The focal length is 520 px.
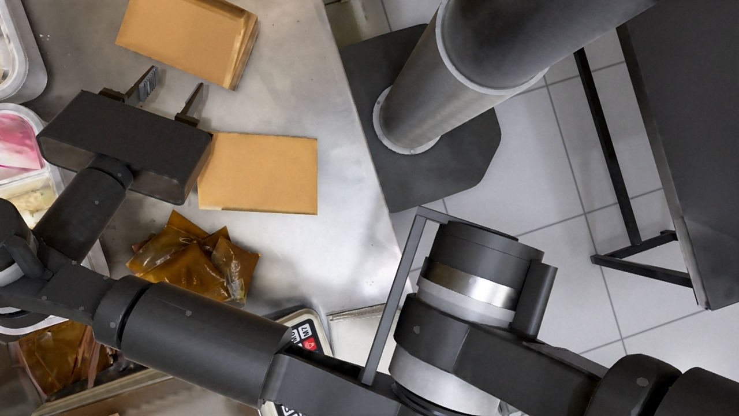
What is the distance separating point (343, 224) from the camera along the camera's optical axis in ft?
2.232

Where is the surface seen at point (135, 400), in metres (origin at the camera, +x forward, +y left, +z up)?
(0.550, 0.249, -0.205)

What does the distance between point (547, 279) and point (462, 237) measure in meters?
0.057

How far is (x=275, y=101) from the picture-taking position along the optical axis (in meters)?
0.670

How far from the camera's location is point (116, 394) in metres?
0.539

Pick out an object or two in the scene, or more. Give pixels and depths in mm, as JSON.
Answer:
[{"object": "white condiment box", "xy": [26, 65], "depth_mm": 581}]

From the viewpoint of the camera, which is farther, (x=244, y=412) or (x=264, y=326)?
(x=244, y=412)

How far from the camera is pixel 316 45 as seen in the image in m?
0.673

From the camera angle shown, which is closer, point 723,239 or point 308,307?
point 308,307

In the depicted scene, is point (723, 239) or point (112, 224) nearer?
point (112, 224)

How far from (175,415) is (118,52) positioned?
446 mm

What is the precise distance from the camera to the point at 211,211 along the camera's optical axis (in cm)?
66.6

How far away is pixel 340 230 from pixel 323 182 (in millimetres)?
66

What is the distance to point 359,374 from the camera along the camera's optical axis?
364 mm

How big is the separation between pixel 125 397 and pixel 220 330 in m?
0.276

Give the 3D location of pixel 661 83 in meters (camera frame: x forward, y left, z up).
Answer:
(1.065, -0.604, 0.257)

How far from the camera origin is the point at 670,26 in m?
1.064

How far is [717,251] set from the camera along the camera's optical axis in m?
1.080
